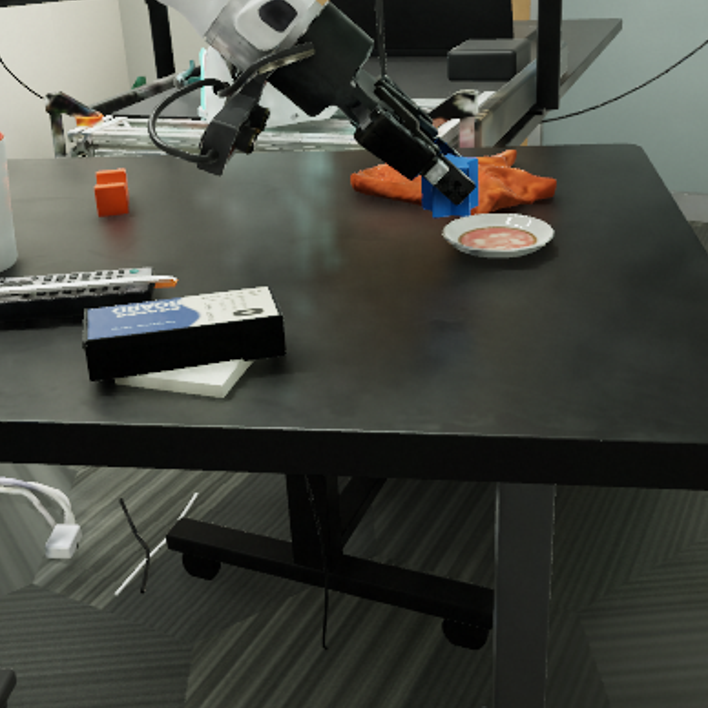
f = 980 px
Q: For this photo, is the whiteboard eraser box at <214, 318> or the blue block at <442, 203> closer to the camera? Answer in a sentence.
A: In the comparison between the whiteboard eraser box at <214, 318> and the blue block at <442, 203>, the closer to the camera is the whiteboard eraser box.
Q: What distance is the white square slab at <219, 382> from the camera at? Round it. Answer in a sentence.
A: The estimated depth of the white square slab at <219, 382> from the camera is 60 centimetres.
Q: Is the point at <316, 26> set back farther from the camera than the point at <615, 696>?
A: No
